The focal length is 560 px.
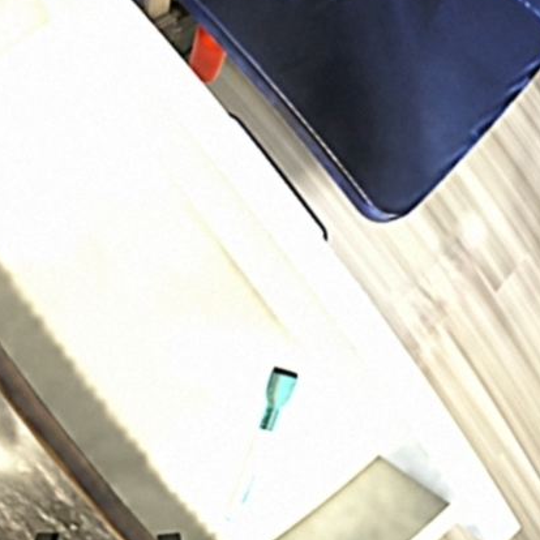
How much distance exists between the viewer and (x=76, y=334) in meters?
0.372

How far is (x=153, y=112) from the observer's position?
0.292m

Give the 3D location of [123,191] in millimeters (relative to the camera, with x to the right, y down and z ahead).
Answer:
(-103, -55, 383)

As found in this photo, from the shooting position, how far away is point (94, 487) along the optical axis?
212mm

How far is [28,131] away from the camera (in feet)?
1.206

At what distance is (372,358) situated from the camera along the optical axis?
0.269 m

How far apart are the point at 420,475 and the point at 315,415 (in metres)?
0.102

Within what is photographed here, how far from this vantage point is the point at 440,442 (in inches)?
10.91

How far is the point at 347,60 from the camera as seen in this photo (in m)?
0.327

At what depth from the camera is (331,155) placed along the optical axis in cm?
32.2

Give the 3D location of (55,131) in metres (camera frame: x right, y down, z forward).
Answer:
(-0.154, -0.099, 0.372)

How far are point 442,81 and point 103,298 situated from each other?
0.890 ft

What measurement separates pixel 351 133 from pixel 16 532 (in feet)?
0.887

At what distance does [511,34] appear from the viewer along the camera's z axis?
360 mm

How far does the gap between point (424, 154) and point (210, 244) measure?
160 mm

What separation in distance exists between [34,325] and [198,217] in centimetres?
14.0

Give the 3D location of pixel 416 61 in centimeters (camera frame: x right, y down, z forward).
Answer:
(10.0, -12.8, 33.9)
